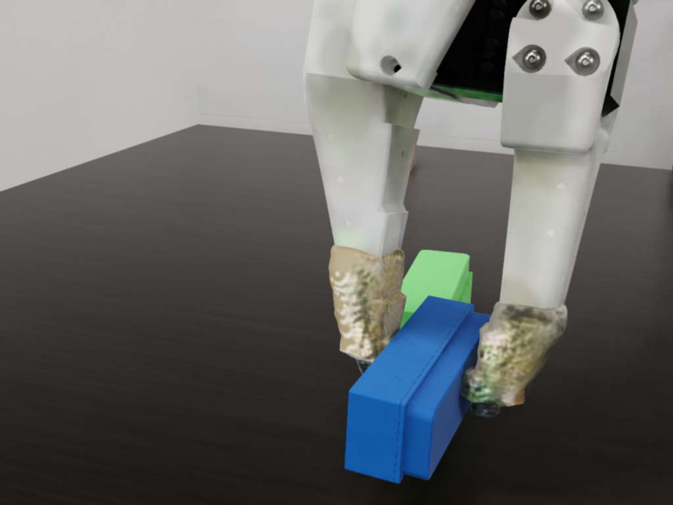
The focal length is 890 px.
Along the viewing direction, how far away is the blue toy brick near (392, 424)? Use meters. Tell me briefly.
Depth: 0.179 meters.
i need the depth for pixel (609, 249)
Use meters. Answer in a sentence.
I'd estimate 0.367 meters.
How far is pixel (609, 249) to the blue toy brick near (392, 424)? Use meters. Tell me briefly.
0.216 meters or so.
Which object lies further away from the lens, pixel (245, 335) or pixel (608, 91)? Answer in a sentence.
Pixel (245, 335) is further away.
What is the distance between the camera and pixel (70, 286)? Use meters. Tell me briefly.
Close to 0.318 meters.
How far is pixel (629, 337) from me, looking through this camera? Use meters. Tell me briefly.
Roughly 0.284 meters from the viewpoint.
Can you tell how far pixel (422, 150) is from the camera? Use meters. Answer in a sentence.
It's 0.537 meters away.
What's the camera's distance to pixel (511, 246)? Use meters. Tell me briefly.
Depth: 0.188 meters.
